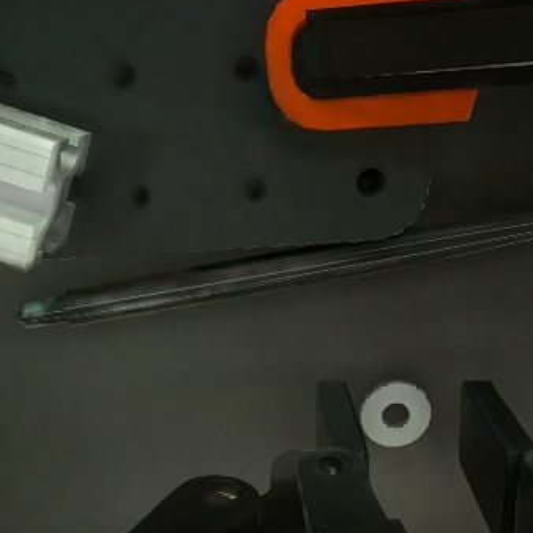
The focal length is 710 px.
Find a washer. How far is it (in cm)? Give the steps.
Pixel: (388, 391)
Endpoints: (359, 413), (430, 413)
Size in the image = 430 − 359 = 71 px
Actual size ≈ 1.8 cm
Depth = focal length × actual size / size in the image = 710 × 1.8 / 71 = 18.0 cm
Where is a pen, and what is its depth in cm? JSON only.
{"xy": [161, 290], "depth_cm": 16.4}
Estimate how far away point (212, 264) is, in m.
0.167
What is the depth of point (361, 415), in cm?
18.1
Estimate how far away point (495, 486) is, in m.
0.140
